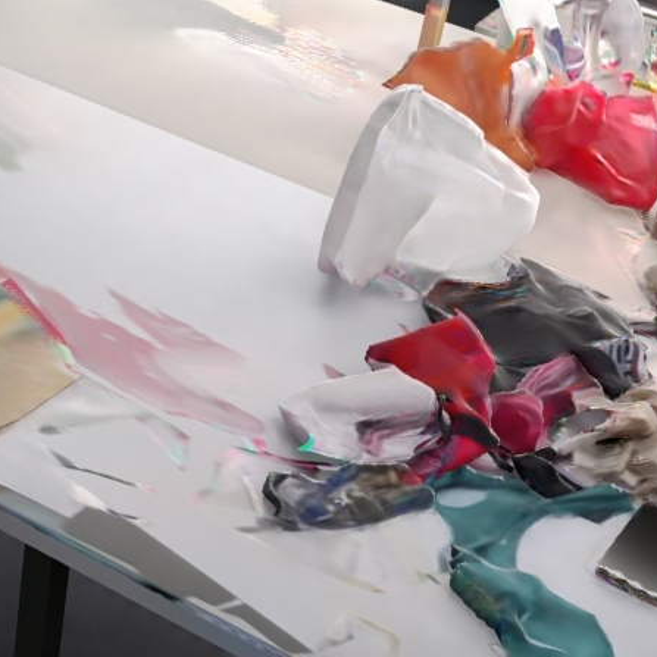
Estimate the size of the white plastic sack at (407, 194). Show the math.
Physical size: about 25.4 cm
Opposite edges: (344, 170), (518, 238)
Apparent size = sqrt((518 - 344)^2 + (238 - 170)^2) = 187 px
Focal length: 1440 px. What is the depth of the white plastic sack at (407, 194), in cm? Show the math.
Depth = focal length * physical size / apparent size = 1440 * 25.4 / 187 = 195.6 cm
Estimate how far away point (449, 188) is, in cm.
188.6
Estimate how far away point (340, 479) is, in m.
1.61
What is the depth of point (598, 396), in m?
1.80
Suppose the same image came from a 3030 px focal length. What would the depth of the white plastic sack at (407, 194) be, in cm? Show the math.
Depth = focal length * physical size / apparent size = 3030 * 25.4 / 187 = 411.6 cm
